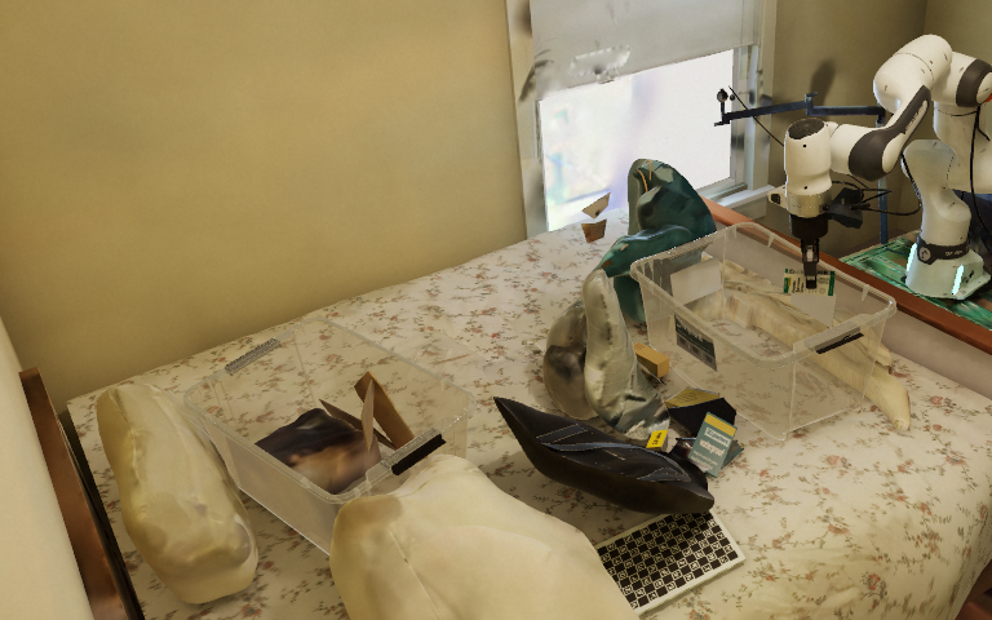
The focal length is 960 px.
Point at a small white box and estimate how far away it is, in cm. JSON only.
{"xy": [791, 277], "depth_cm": 203.7}
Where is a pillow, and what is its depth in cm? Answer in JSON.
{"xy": [168, 501], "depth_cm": 181.5}
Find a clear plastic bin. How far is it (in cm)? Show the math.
Pixel: (708, 350)
Opposite edges: (636, 260), (867, 386)
Span in the image = sqrt((867 - 636)**2 + (386 - 260)**2) = 263 px
Actual span ~ 62.7 cm
Depth = focal length * actual span / span in the image = 960 * 62.7 / 263 = 228.9 cm
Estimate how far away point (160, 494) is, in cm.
182.5
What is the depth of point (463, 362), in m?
2.555
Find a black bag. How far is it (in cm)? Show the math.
Pixel: (646, 472)
Opposite edges: (513, 433), (714, 504)
Span in the image = sqrt((714 - 513)**2 + (504 - 433)**2) = 213 px
Actual span ~ 42.3 cm
Depth = focal length * actual span / span in the image = 960 * 42.3 / 213 = 190.6 cm
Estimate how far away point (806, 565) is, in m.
1.866
